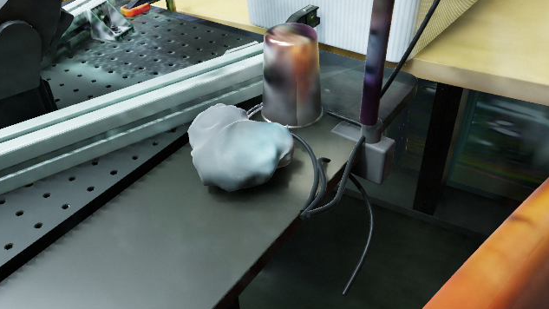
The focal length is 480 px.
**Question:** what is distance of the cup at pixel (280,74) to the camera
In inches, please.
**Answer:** 18.1 in

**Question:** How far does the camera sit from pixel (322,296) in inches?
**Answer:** 48.5 in

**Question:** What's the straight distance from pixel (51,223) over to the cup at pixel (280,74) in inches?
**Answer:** 9.4 in

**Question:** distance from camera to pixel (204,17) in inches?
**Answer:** 30.8 in

